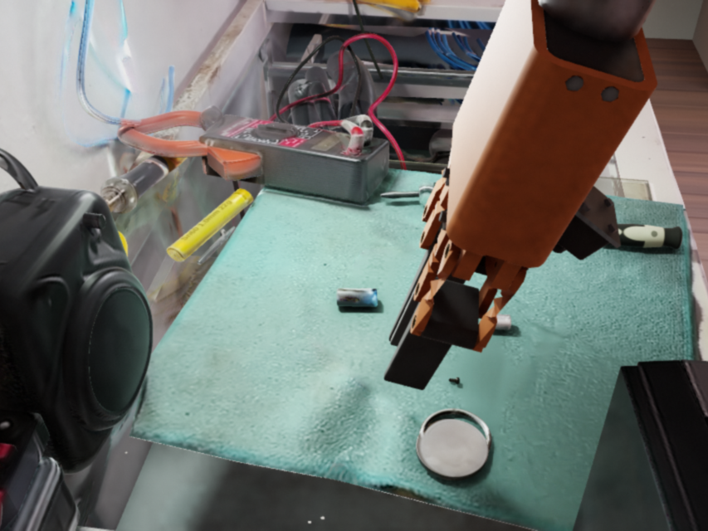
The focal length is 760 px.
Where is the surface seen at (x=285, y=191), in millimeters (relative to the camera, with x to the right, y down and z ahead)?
(-56, -60, 617)

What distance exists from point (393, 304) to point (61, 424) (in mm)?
222

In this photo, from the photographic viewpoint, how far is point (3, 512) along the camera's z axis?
0.330m

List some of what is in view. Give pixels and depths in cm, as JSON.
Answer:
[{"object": "silver metal disc", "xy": [442, 451], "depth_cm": 41.2}, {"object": "yellow solder tube", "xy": [233, 208], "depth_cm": 58.7}, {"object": "black portable speaker", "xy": [8, 301], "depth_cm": 33.5}]

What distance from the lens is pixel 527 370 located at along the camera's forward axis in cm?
46.1

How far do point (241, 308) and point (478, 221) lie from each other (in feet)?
0.893

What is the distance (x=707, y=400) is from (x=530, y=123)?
99 mm

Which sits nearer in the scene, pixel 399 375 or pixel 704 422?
pixel 704 422

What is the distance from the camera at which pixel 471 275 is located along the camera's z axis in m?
0.291

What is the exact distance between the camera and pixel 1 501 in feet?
1.072

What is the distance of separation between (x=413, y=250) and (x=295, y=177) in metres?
0.119

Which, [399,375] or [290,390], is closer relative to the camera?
[399,375]

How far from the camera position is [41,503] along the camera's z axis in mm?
348

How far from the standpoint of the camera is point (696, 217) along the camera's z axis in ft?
6.619

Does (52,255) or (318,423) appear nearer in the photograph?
(52,255)

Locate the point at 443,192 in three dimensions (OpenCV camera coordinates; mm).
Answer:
(39, -32, 334)

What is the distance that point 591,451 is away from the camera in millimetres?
414

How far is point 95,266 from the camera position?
0.399 metres
